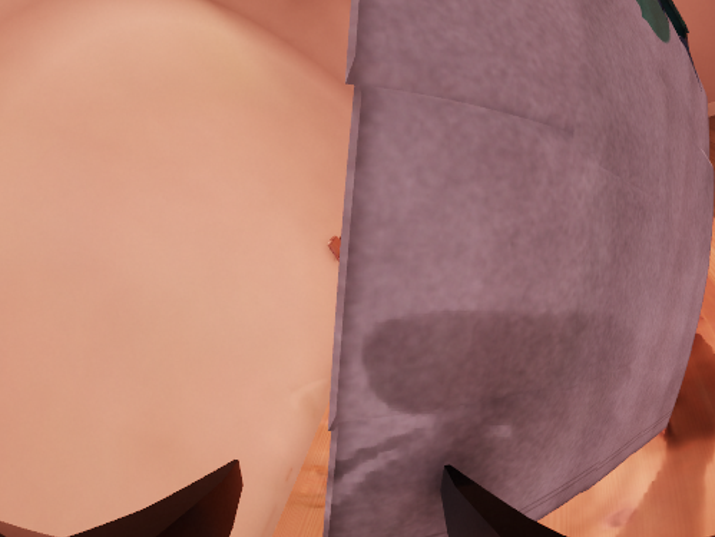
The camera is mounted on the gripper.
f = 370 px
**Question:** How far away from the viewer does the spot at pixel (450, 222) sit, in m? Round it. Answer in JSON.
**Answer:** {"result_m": 0.08}

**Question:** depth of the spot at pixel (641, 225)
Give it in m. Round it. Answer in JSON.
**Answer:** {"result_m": 0.12}

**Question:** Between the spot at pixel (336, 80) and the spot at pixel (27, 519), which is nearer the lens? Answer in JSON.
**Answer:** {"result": "spot at pixel (27, 519)"}

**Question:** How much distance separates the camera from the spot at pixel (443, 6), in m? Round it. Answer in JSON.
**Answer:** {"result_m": 0.07}

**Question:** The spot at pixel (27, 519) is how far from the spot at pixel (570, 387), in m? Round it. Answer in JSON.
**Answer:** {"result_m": 0.47}

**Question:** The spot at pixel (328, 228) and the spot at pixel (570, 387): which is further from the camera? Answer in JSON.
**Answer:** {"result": "spot at pixel (328, 228)"}

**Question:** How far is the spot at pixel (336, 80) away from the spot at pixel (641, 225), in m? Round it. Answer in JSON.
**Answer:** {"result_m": 1.28}

